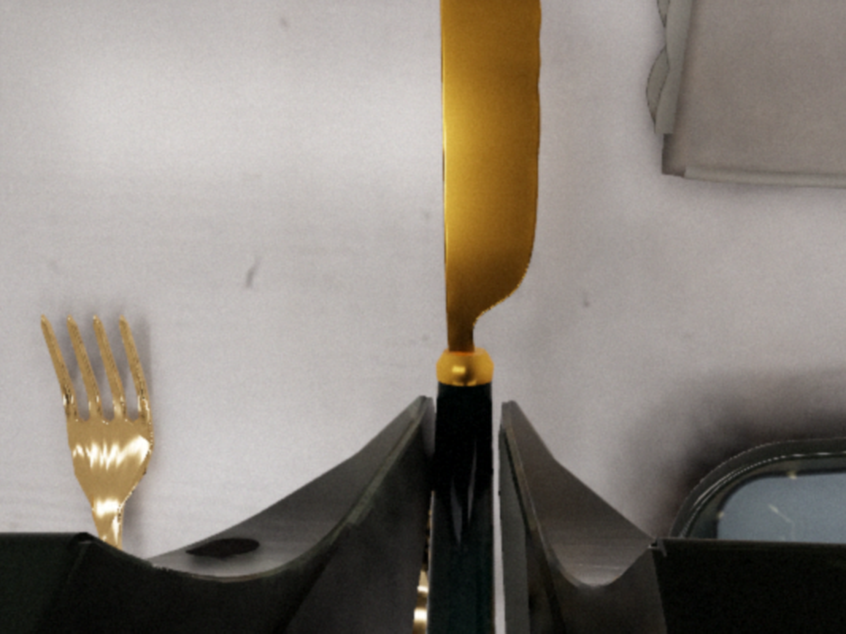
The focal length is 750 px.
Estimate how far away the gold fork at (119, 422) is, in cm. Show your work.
Actual size ≈ 2.5 cm
Edge pixels: (68, 435), (152, 415)
Size in the image = √((152 − 68)² + (435 − 415)²) = 86 px
Depth = focal length × actual size ÷ size in the image = 750 × 2.5 ÷ 86 = 21.8 cm
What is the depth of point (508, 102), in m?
0.13
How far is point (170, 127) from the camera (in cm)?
19.7
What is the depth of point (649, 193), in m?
0.20
